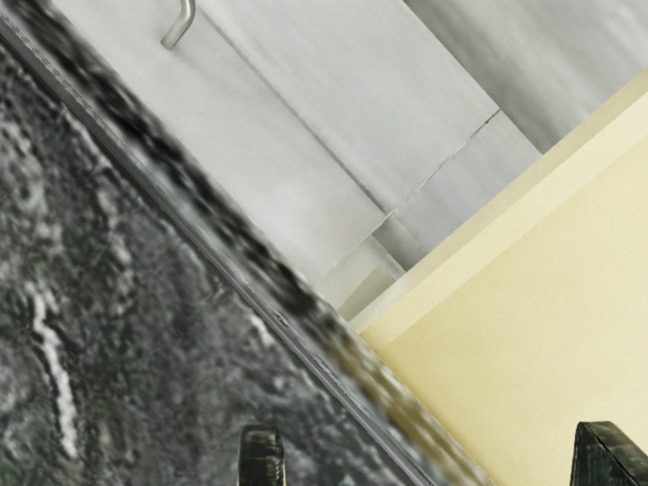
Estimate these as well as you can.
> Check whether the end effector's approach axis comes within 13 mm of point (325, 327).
no
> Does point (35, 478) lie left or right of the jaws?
left
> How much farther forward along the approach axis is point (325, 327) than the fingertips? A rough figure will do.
19 cm
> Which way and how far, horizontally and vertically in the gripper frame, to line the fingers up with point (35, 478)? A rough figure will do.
left: 15 cm, down: 12 cm
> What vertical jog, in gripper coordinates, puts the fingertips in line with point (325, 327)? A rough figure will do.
down: 3 cm
